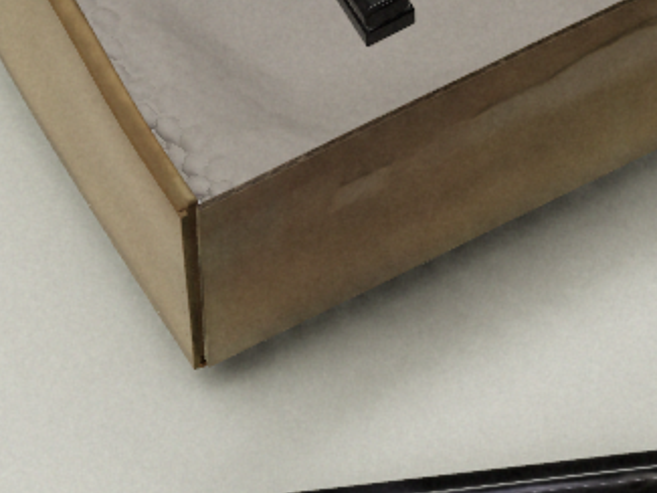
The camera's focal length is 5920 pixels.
Input: What depth would a depth sensor at the camera report for the surface at (215,285)? Measure in metres.
Output: approximately 1.99 m
Input: What depth would a depth sensor at the camera report for the surface at (164,249)? Measure in metres.
Output: approximately 1.99 m
Input: What depth would a depth sensor at the camera report for the surface at (488,213)? Measure in metres.
Output: approximately 2.05 m
Input: What depth would a depth sensor at the camera report for the surface at (623,403)? Measure in metres.
Output: approximately 2.05 m
Input: What depth would a depth sensor at the camera report for the surface at (47,152)? Measure in metres.
Output: approximately 2.09 m
Input: What depth would a depth sensor at the camera report for the surface at (470,227)? Measure in metres.
Output: approximately 2.05 m
Input: How much distance separates the camera from the surface at (96,136)? Measure in metres.
Output: approximately 2.01 m
Input: Estimate the true distance between the surface at (470,227) and the surface at (96,136). Measure in metres.
Output: approximately 0.14 m
